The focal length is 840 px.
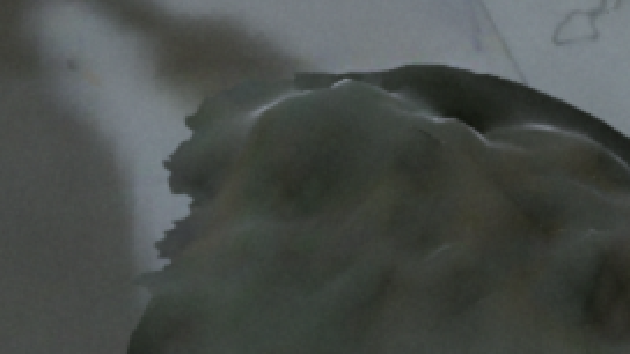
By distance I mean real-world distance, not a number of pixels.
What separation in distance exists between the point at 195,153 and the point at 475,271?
5.85 inches

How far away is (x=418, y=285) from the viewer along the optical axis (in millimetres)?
253

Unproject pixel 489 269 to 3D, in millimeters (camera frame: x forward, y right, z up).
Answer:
(248, 52, -28)

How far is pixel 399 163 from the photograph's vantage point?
11.08 inches

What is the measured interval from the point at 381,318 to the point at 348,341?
0.013m

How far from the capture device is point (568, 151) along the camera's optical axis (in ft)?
0.913

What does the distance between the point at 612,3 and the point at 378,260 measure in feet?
1.289

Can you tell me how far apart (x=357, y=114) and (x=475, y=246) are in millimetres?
70

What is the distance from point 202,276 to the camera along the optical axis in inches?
12.16

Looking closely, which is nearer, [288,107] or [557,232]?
[557,232]

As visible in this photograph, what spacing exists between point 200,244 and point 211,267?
0.61 inches

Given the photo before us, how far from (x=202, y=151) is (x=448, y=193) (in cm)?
12.1

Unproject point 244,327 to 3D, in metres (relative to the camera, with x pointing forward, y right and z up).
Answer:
(0.285, -0.023, -0.050)

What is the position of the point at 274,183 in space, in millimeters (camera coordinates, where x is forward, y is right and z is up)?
(314, -14, -3)

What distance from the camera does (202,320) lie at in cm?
29.6

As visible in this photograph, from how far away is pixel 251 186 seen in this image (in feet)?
1.056

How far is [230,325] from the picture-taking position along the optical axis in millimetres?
288

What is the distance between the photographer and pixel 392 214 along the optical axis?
0.273 metres

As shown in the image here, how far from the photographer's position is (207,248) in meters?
0.319
